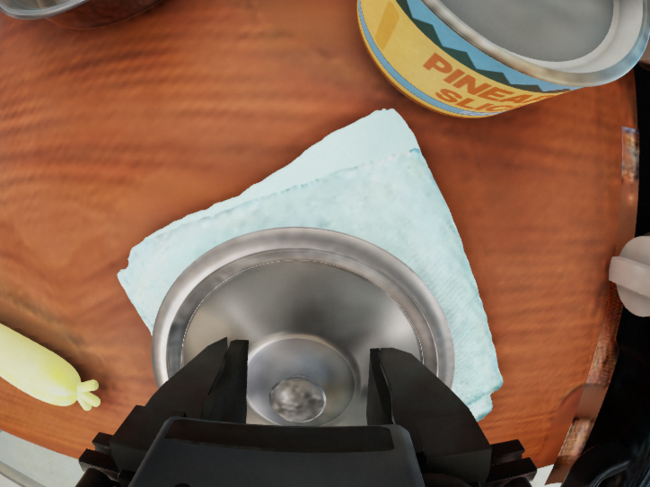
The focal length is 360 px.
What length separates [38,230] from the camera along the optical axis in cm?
10.6

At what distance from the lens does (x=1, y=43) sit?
0.091 m

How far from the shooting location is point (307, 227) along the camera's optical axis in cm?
9.8

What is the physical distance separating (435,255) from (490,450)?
0.061 m

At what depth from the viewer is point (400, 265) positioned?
0.326 ft

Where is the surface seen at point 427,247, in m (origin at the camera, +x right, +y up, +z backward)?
(0.030, -0.001, -0.102)

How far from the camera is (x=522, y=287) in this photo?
11.2 centimetres

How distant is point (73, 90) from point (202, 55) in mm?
51

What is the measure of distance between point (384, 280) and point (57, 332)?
12.9 centimetres

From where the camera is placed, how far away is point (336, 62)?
0.322 ft

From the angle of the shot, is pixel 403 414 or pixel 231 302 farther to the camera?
pixel 231 302

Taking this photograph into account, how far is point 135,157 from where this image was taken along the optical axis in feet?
0.336

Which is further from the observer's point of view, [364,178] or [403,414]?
[364,178]

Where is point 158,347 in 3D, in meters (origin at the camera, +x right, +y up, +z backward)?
(-0.054, -0.034, -0.105)

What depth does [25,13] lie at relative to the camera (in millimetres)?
63

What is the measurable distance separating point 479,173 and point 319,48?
6.3 centimetres
